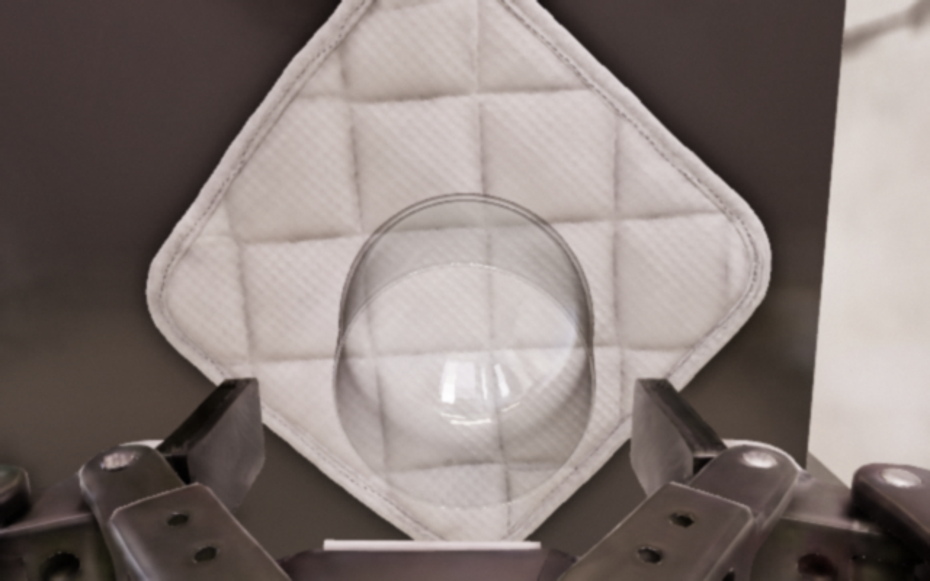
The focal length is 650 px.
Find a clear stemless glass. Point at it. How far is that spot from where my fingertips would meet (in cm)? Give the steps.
Where the fingertips would meet: at (447, 396), depth: about 16.1 cm
Clear stemless glass: at (455, 289), depth: about 26.6 cm
Ahead = object depth - fingertip depth = 26.6 - 16.1 = 10.5 cm
Right of the fingertips: about 0.0 cm
Down from the fingertips: about -2.7 cm
Straight-line distance = sqrt(ahead^2 + right^2 + down^2) = sqrt(10.5^2 + 0.0^2 + (-2.7)^2) = 10.8 cm
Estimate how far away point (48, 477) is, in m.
0.307
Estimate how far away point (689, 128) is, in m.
0.268
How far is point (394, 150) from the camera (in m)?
0.261
